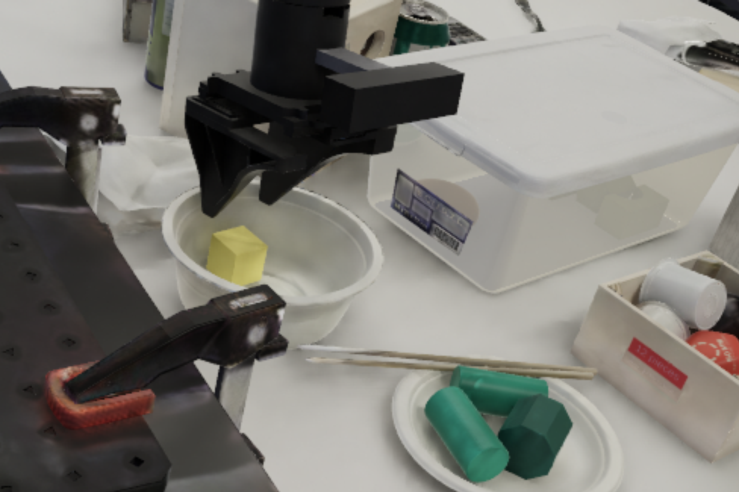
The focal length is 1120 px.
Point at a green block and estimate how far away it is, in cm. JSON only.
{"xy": [527, 429], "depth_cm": 68.0}
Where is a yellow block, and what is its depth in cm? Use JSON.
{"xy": [230, 259], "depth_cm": 78.6}
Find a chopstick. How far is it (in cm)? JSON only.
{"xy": [447, 359], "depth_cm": 75.5}
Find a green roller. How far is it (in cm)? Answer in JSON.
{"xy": [467, 447], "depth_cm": 67.6}
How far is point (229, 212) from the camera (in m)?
0.816
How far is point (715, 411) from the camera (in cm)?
73.8
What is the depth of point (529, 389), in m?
0.729
